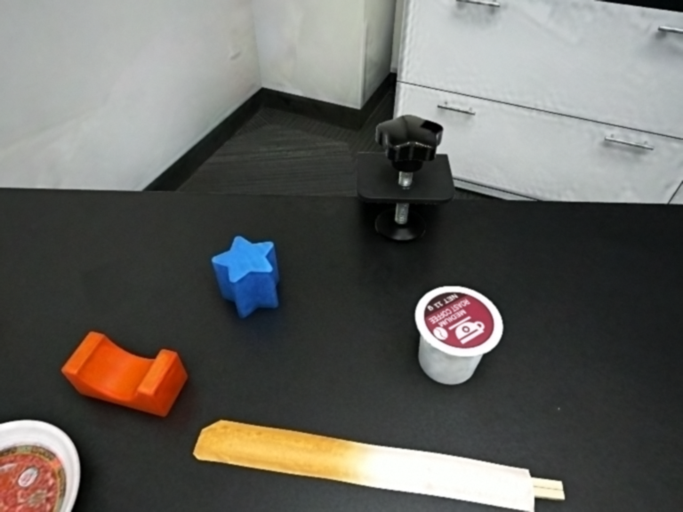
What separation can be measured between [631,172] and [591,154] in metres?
0.134

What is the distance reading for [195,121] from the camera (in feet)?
5.730

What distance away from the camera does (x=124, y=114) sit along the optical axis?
4.697 feet

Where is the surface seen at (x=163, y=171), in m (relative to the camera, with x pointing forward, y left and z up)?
(1.667, 0.631, 0.301)

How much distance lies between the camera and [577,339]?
1.054 feet

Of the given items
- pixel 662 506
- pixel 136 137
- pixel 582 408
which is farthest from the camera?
pixel 136 137

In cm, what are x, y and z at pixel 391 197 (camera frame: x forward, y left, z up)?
(35.5, -3.8, 4.4)

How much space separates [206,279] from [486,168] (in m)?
1.486

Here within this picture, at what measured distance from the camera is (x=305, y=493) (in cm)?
25.4

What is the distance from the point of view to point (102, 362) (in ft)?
0.945

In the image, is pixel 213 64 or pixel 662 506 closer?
pixel 662 506

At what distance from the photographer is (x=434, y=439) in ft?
0.899

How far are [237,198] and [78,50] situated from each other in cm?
110.7

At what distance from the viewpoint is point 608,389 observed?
0.295 m

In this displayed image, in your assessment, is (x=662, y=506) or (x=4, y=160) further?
(x=4, y=160)

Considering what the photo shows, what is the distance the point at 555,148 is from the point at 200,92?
1250mm

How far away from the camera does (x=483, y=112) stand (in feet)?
5.043
